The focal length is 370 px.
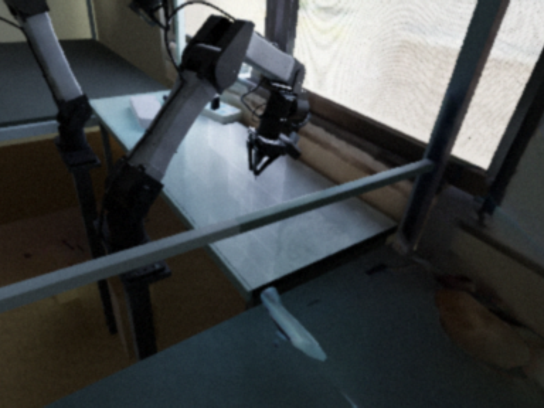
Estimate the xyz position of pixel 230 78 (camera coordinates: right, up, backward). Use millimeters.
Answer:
(-75, 223, -657)

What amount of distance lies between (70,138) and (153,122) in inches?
17.09

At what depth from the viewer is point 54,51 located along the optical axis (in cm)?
82.2

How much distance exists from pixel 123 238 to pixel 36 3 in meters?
0.541

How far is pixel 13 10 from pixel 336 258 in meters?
0.868

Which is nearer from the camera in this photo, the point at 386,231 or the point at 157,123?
the point at 157,123

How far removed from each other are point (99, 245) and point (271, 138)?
66.6 cm

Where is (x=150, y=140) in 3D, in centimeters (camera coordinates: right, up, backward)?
(-20.5, 10.7, -61.7)

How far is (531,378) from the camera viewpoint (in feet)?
1.955

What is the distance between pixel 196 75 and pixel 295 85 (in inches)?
11.26

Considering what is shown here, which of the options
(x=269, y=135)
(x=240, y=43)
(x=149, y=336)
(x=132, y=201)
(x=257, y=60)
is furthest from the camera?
(x=269, y=135)

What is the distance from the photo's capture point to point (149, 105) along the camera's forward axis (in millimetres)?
1261

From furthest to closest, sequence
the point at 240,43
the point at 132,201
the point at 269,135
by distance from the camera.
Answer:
the point at 269,135, the point at 240,43, the point at 132,201

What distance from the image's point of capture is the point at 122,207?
63.6 centimetres

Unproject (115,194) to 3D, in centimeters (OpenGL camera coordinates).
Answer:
(-26.4, 1.5, -61.1)

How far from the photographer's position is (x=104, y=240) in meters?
0.683

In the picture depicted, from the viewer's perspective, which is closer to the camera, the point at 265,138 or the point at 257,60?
the point at 257,60

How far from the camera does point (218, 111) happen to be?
1273 millimetres

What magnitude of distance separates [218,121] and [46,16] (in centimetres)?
58.8

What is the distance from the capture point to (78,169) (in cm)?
90.5

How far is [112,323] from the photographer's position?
1.338 m

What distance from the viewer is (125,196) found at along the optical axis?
1.946 ft
